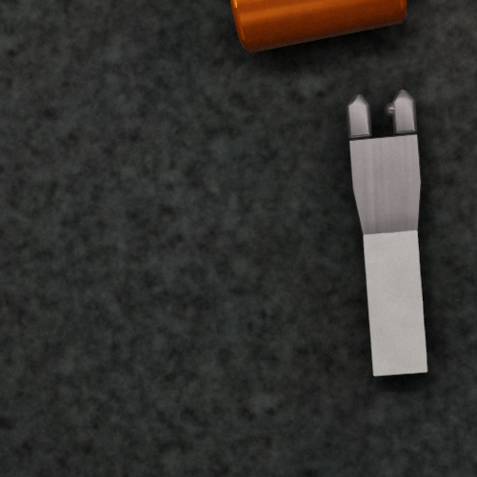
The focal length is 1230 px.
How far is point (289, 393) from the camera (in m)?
0.237
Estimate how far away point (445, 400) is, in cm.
23.3
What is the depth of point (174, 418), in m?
0.239
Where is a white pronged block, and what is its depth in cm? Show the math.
Position in the image: (384, 183)
Edges: (383, 137), (400, 374)
Span in the image = sqrt((400 - 383)^2 + (374 - 137)^2) = 238 px
True span ≈ 4.4 cm
Distance from the camera = focal length * true span / span in the image = 1230 * 4.4 / 238 = 22.7 cm
